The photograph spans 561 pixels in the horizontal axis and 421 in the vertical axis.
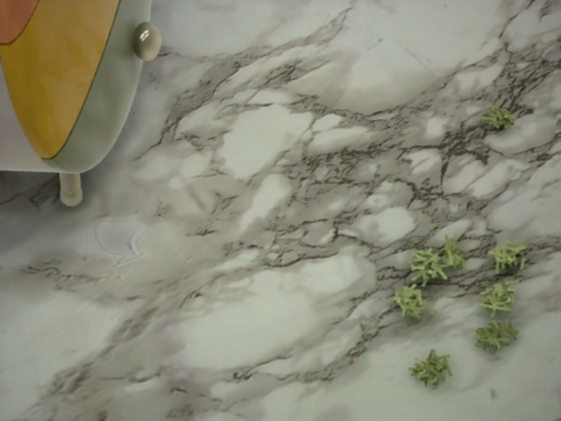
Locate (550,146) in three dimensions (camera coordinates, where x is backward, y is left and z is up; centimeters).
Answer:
(-94.9, -14.7, 3.5)

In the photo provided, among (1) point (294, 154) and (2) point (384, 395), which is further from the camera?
(1) point (294, 154)

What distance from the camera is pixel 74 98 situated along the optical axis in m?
0.871

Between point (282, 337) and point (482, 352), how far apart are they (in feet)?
0.340

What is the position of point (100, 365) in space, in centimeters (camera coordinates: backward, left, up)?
(-90.6, 9.4, -8.1)

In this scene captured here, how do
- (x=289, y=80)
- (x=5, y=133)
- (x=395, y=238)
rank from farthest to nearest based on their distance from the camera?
(x=289, y=80), (x=395, y=238), (x=5, y=133)

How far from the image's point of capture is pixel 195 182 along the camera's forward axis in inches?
38.15

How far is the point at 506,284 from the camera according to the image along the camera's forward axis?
2.910ft

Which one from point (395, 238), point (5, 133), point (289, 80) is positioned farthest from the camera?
point (289, 80)

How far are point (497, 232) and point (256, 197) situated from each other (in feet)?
0.442

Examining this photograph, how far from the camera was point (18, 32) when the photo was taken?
80.5 centimetres

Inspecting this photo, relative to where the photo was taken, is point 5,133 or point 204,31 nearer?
point 5,133

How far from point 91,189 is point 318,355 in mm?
175

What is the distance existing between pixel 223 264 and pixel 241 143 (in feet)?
0.271

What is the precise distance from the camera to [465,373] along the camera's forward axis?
0.873m

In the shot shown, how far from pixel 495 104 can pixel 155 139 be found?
0.194 m

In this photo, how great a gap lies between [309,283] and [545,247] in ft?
0.411

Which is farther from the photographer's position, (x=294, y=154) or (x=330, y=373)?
(x=294, y=154)

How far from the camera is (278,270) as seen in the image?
92.6cm

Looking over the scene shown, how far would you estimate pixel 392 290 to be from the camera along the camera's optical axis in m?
0.908

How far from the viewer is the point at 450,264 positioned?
89.9cm

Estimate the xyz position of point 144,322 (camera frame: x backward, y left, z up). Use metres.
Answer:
(-0.918, 0.072, -0.059)

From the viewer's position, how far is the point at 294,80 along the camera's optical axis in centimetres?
100.3
